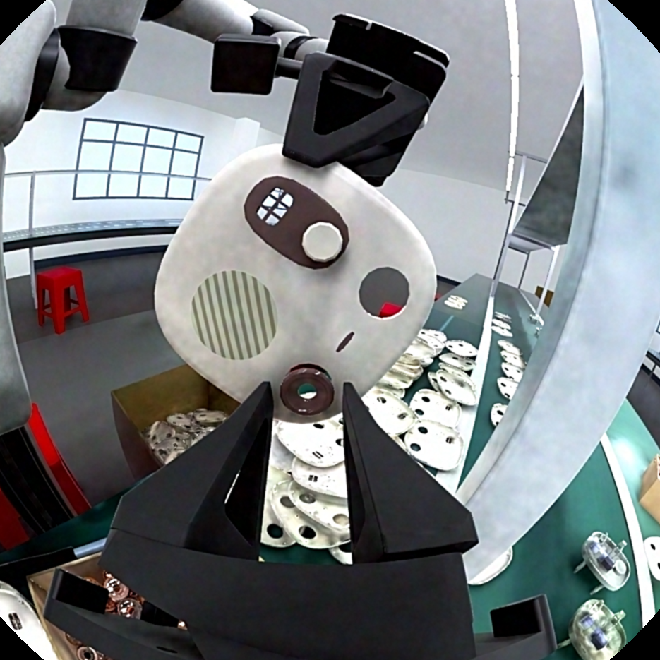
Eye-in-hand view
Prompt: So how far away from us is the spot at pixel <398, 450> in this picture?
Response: About 0.070 m.

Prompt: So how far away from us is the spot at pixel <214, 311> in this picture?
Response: About 0.110 m.

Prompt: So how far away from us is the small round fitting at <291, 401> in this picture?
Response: About 0.114 m.

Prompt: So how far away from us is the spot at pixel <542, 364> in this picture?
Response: About 0.094 m.

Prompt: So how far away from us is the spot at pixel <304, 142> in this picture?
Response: About 0.092 m.

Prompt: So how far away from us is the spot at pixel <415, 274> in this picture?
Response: About 0.108 m.

